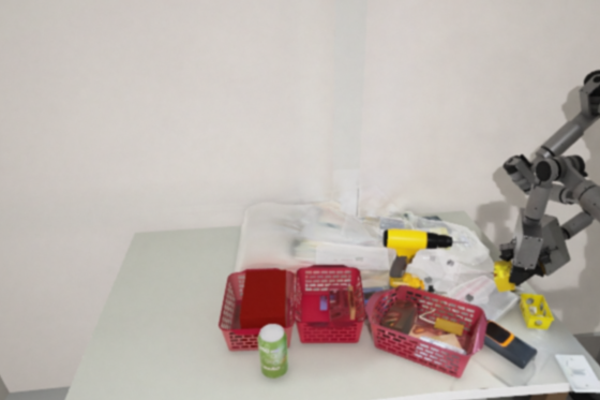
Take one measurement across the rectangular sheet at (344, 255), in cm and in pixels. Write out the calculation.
Actual size: about 21.9 cm
Edges: (316, 253), (388, 259)
Size in the image = sqrt((388 - 316)^2 + (259 - 253)^2) = 72 px
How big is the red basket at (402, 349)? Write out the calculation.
Actual size: about 28.9 cm
Edges: (365, 308), (483, 347)
Size in the image = sqrt((483 - 365)^2 + (347 - 308)^2) = 124 px
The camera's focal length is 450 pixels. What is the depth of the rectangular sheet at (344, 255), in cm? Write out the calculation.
Depth = focal length * actual size / size in the image = 450 * 21.9 / 72 = 136.9 cm
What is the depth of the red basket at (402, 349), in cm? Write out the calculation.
Depth = focal length * actual size / size in the image = 450 * 28.9 / 124 = 104.9 cm
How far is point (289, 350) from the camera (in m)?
1.134
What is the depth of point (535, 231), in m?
1.031
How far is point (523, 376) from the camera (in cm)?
106.6
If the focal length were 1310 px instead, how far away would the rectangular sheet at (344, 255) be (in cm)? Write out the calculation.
Depth = focal length * actual size / size in the image = 1310 * 21.9 / 72 = 398.5 cm
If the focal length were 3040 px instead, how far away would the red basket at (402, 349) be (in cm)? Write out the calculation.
Depth = focal length * actual size / size in the image = 3040 * 28.9 / 124 = 708.5 cm
